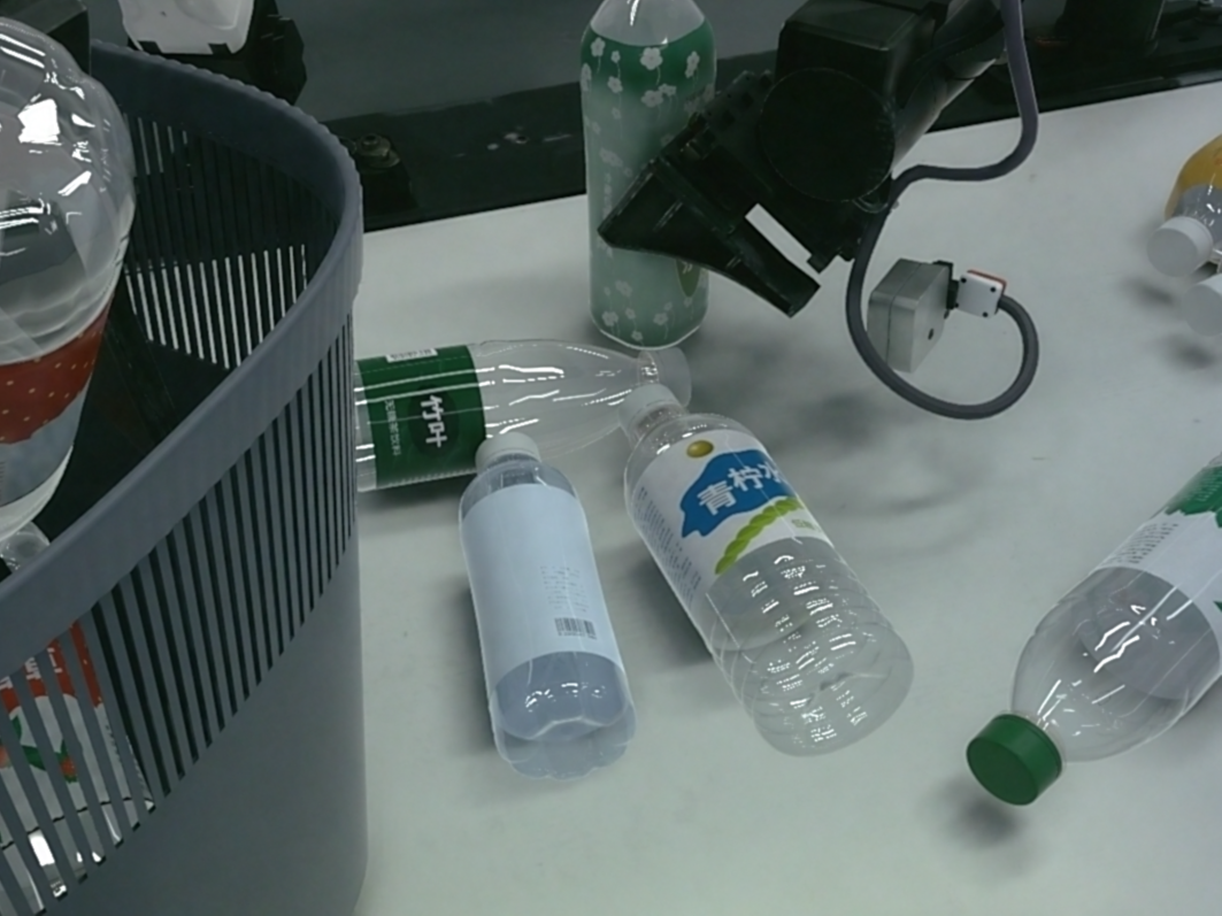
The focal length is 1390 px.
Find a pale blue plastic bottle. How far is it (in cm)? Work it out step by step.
Position in the image: (569, 726)
Edge pixels: (479, 630), (603, 598)
Size in the image = sqrt((603 - 479)^2 + (630 - 598)^2) = 128 px
True size: about 5.4 cm
Depth = focal length * true size / size in the image = 1390 * 5.4 / 128 = 58.6 cm
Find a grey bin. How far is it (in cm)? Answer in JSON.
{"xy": [252, 597], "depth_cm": 33.8}
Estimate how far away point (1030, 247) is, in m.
0.84
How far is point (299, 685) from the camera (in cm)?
38.8
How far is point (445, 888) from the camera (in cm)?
53.6
